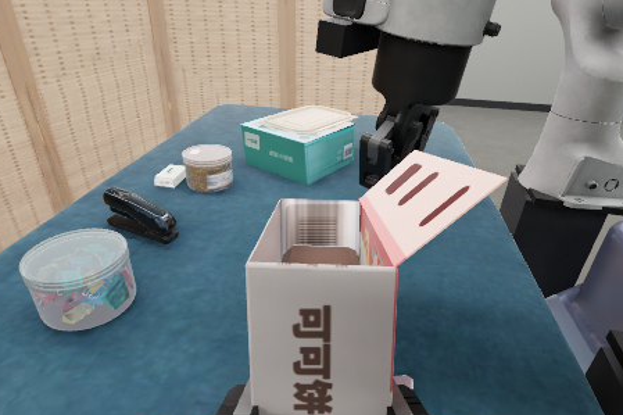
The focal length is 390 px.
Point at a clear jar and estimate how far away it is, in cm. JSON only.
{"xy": [194, 176], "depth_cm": 69.0}
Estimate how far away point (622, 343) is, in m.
0.414
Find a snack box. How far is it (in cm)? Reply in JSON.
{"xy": [322, 353], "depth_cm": 11.6}
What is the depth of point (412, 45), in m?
0.298
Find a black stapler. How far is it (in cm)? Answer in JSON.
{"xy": [139, 211], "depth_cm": 54.9}
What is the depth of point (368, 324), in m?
0.113
